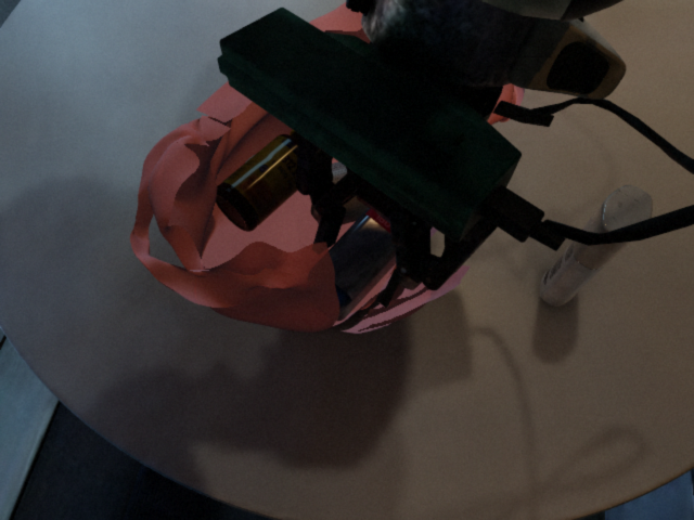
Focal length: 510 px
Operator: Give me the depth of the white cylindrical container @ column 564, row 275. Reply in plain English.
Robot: The white cylindrical container @ column 564, row 275 sits about 39.2 cm away.
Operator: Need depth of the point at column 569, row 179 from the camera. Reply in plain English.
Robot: The depth is 49.8 cm.
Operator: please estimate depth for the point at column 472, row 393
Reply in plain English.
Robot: Estimated at 39.9 cm.
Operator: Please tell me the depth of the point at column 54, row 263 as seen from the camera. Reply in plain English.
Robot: The depth is 44.4 cm.
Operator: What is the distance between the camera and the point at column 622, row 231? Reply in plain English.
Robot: Roughly 19.2 cm from the viewpoint.
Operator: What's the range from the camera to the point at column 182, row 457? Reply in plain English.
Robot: 37.3 cm.
